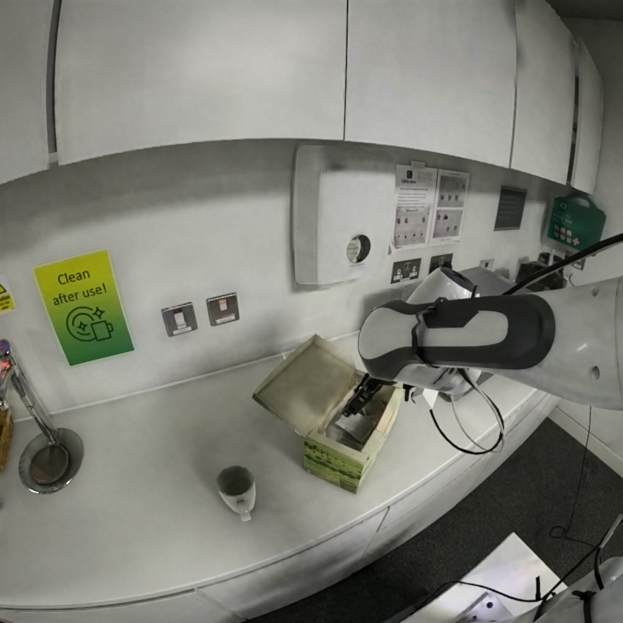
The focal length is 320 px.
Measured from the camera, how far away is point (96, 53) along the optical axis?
0.804 feet

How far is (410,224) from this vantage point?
3.373 feet

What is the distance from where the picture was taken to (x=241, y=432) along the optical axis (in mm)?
729

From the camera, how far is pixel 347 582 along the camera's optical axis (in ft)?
3.32

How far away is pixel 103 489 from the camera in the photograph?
529 millimetres

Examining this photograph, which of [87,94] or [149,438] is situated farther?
[149,438]

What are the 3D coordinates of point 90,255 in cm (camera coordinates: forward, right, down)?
(60.1, -51.2, -12.9)

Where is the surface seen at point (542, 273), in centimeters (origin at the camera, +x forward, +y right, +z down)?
(21.5, 19.4, -3.2)

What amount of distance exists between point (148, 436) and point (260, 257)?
557mm

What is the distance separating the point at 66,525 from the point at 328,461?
60.7cm

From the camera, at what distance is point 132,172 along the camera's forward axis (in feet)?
1.88

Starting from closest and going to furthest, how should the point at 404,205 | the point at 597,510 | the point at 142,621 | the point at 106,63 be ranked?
the point at 106,63
the point at 142,621
the point at 404,205
the point at 597,510

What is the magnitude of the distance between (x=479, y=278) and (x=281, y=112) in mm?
845

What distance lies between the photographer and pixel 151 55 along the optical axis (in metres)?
0.28

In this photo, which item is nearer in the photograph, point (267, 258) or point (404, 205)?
point (267, 258)

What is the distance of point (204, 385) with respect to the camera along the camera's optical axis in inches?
34.21

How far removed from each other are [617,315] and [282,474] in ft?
2.17
